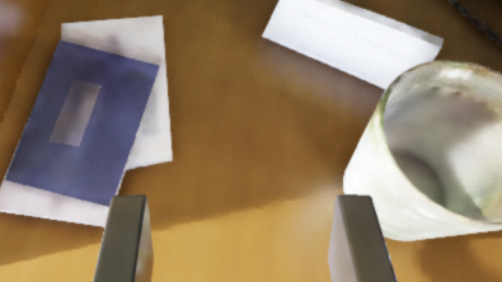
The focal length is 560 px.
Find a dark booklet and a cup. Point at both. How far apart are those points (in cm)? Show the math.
Dark booklet: at (70, 170), depth ≈ 26.5 cm
Cup: at (496, 158), depth ≈ 25.6 cm
Gap in the image plane ≈ 19.8 cm
Depth gap = 26.5 - 25.6 = 0.9 cm
Distance = √(gap in the image plane² + depth gap²) = √(19.8² + 0.9²) = 19.8 cm
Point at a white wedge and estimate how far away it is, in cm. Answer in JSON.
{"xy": [304, 18], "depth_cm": 30.6}
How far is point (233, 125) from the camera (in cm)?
29.3
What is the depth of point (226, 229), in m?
0.266
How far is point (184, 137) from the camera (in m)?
0.286
